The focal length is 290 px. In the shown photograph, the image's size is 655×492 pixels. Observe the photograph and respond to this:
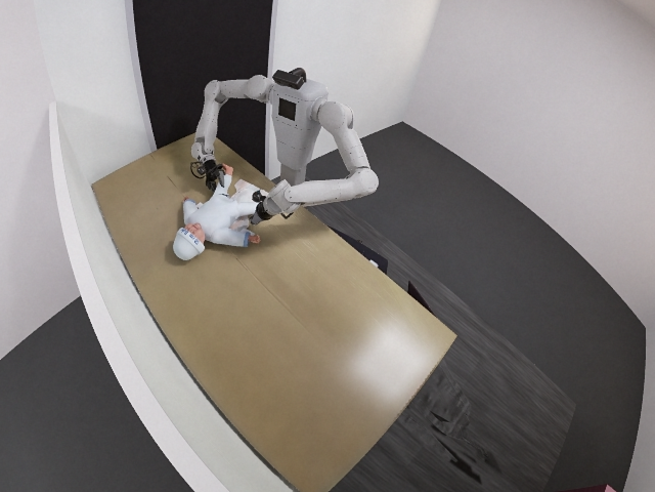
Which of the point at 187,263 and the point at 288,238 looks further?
the point at 288,238

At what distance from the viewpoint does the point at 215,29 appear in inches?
48.61

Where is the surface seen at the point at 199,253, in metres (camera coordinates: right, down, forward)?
(-0.511, 0.031, 1.082)

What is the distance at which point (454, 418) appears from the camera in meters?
1.51

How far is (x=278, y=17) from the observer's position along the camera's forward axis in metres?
1.46

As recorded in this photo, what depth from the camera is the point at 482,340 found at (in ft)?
6.18

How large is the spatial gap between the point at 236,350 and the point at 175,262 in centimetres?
45.1

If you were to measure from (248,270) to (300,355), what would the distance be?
0.39 meters

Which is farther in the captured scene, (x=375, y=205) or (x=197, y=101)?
(x=375, y=205)

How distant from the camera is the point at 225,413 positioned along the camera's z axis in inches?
30.52

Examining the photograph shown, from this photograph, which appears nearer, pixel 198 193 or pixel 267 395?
pixel 267 395

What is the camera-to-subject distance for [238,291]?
1049mm

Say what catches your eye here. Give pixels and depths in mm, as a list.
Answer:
- baby doll [212,214]: 1117 mm

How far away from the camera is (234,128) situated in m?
1.88

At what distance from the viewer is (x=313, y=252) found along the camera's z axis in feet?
3.97

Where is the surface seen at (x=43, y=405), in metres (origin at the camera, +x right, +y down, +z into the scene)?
(-1.881, 1.054, 1.048)

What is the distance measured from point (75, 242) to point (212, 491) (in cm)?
51.9

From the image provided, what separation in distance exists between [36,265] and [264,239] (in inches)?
61.63
